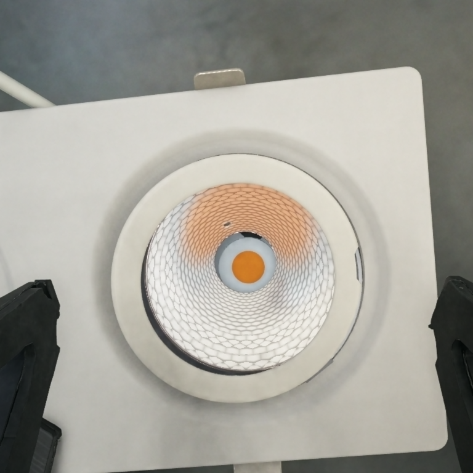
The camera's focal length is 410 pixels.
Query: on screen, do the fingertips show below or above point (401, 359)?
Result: above
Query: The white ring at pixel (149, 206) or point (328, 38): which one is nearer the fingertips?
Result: the white ring at pixel (149, 206)
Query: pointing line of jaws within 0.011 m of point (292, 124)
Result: no
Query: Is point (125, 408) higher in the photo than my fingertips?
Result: no
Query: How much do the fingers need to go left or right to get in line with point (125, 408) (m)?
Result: left 0.041 m
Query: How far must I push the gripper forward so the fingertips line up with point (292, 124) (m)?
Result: 0.069 m
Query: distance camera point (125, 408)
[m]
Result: 0.149 m
